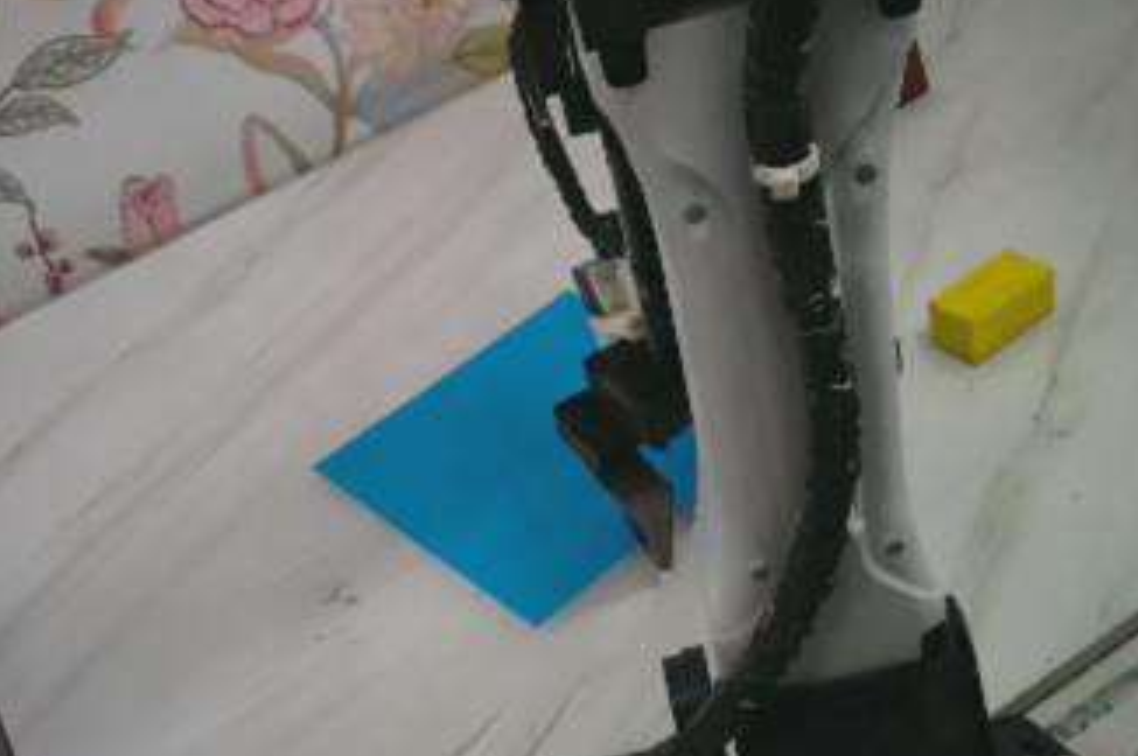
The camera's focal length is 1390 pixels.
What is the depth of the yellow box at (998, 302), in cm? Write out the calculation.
True size ≈ 6.9 cm
Opposite edges: (934, 346), (1053, 266)
Size in the image = √((1053 − 934)² + (346 − 266)²) = 143 px
Depth = focal length × true size / size in the image = 1390 × 6.9 / 143 = 67.1 cm
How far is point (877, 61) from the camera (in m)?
0.259
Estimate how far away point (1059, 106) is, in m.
0.863
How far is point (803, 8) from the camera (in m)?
0.238
